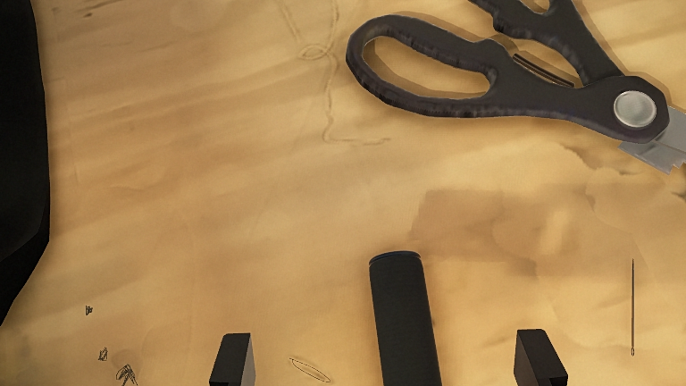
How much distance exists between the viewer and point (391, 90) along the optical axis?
276mm

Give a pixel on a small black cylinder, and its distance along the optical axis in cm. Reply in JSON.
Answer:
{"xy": [401, 271], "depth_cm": 23.5}

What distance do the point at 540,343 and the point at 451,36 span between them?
0.15 meters

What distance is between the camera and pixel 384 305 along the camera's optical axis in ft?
0.77

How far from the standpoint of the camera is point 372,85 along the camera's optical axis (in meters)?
0.28

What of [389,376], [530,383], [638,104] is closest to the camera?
[530,383]

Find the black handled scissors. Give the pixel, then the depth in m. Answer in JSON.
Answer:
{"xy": [602, 81], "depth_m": 0.271}

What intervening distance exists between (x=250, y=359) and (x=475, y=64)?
0.16 meters

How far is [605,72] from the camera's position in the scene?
0.27 meters

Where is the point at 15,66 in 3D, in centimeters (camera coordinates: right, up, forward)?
(-14.9, 5.7, 30.0)

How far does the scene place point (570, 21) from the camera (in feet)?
0.92

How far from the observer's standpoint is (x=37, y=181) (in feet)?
0.91

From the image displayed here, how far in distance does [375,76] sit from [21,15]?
173mm

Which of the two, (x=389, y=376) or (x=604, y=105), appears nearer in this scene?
(x=389, y=376)

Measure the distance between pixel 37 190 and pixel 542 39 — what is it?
0.22 metres

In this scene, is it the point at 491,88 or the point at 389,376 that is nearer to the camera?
the point at 389,376

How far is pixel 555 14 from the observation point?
0.28 m

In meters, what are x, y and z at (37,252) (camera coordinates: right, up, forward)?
(-0.123, -0.024, 0.268)

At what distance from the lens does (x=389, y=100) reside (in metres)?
0.28
